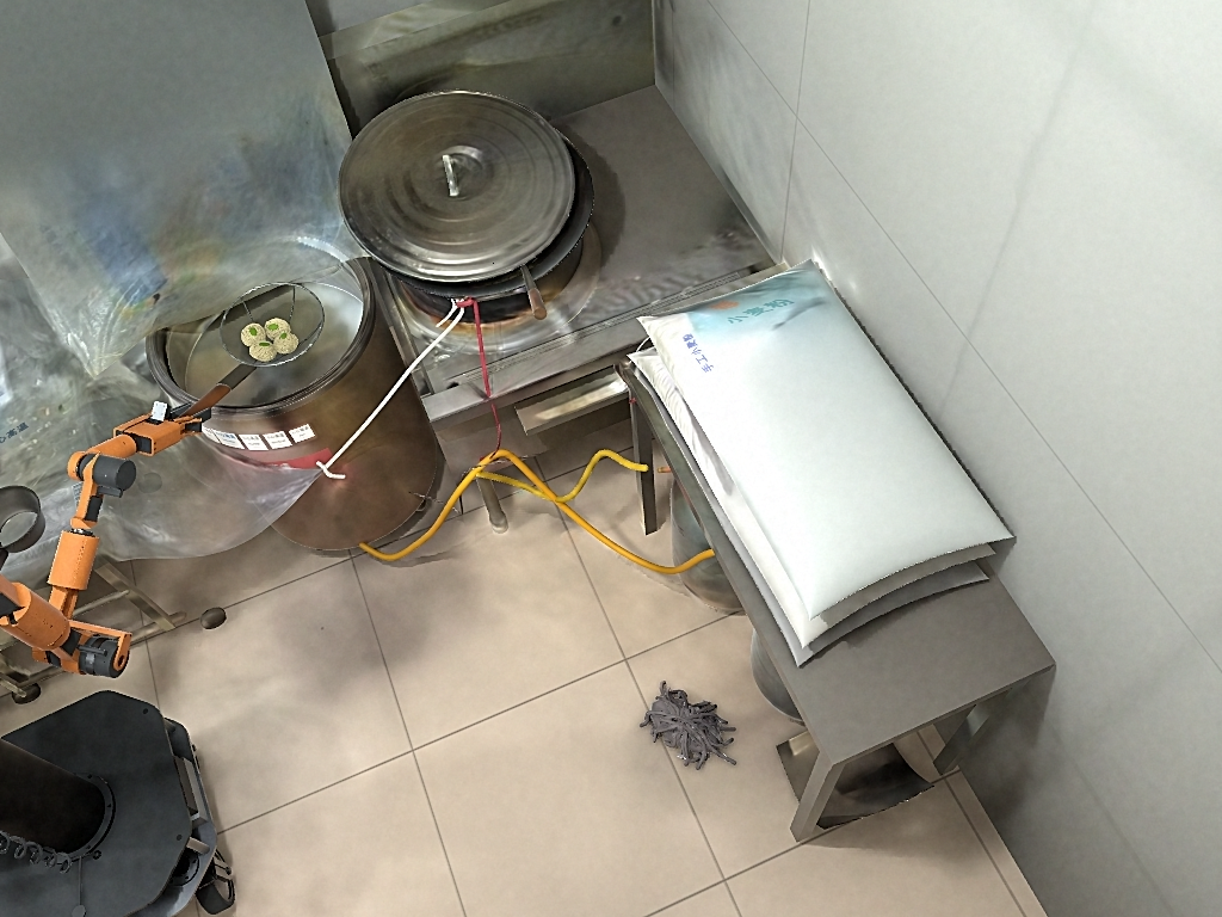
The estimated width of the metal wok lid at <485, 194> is 1.7 feet.
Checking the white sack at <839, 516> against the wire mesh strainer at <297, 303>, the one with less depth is the white sack.
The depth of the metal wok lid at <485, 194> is 7.5 feet.
